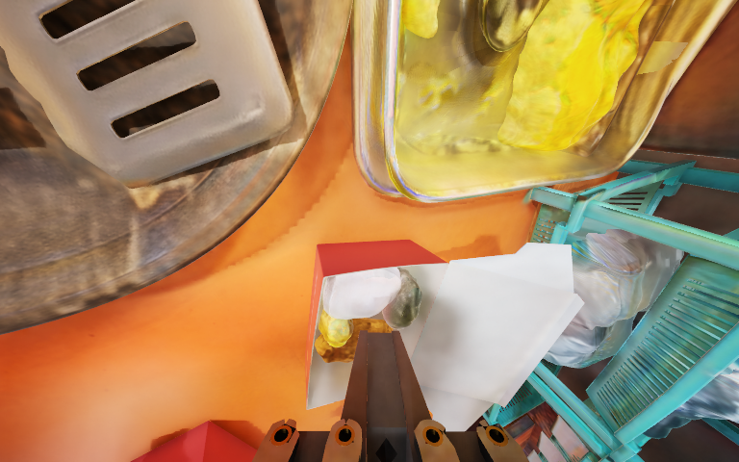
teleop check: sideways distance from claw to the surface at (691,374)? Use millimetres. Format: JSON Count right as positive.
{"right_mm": 270}
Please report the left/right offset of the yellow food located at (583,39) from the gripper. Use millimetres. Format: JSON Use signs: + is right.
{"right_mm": 158}
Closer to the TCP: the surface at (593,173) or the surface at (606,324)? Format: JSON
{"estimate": "surface at (593,173)"}
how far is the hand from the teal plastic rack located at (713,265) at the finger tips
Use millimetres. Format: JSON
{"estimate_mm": 277}
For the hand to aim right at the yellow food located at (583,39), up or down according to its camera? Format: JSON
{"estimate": "up"}
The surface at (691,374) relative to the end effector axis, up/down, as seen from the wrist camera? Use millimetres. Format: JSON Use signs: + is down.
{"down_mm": 62}
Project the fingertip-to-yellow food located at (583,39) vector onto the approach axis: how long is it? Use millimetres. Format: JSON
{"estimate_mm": 72}
